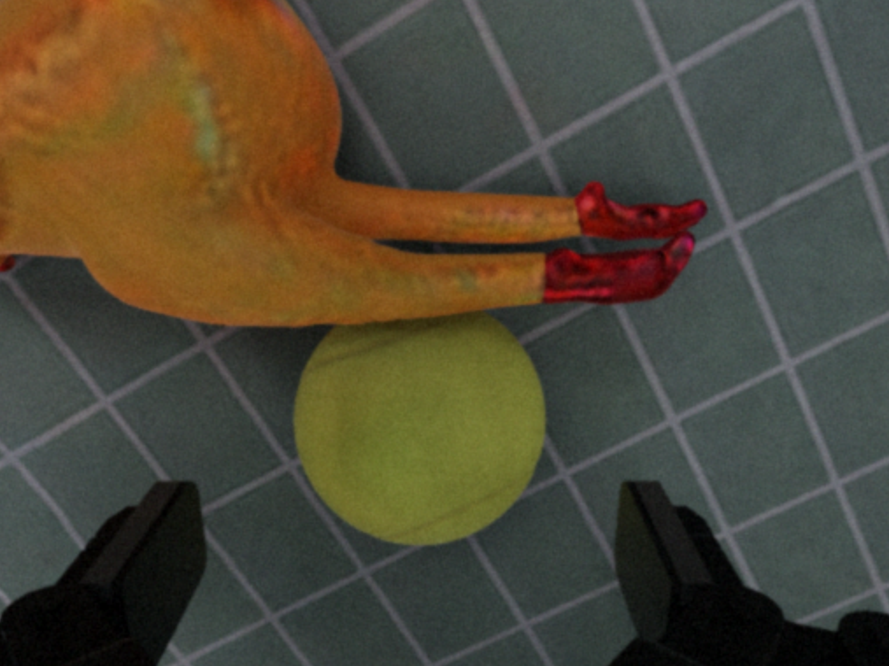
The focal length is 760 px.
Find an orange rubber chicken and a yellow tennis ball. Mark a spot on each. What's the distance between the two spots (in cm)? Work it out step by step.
Orange rubber chicken: pixel (192, 188), depth ≈ 15.4 cm
Yellow tennis ball: pixel (405, 454), depth ≈ 17.3 cm
Offset in the image plane ≈ 6.9 cm
Depth offset = 17.3 − 15.4 = 1.9 cm
Distance = √(offset in the image plane² + depth offset²) = √(6.9² + 1.9²) = 7.2 cm
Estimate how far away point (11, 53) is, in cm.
14.7
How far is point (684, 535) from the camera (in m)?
0.131
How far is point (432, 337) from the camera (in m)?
0.179
